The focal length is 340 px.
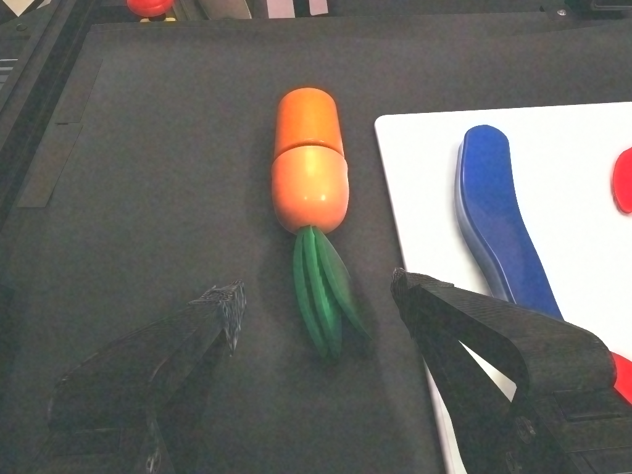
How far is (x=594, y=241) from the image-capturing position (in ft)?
0.57

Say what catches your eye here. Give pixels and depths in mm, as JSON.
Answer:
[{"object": "blue handled utensil", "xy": [506, 248], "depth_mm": 157}]

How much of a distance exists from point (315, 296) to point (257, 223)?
0.215 feet

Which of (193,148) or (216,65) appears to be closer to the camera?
(193,148)

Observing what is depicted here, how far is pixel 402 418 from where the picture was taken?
14.3 cm

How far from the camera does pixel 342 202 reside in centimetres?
15.9

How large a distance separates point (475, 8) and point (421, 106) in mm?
491

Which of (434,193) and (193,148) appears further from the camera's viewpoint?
(193,148)

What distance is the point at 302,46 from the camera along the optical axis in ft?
0.86

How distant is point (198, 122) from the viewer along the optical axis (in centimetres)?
22.4

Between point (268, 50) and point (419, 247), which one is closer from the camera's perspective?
point (419, 247)

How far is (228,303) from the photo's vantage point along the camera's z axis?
0.391 ft

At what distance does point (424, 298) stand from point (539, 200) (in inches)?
4.63

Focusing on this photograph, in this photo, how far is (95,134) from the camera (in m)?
0.22

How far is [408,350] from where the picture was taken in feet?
0.51

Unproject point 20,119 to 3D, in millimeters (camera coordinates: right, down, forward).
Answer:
(-177, -70, 203)

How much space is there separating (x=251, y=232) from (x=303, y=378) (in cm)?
8.0

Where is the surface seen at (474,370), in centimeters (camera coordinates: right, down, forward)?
(5.1, 4.3, 11.0)
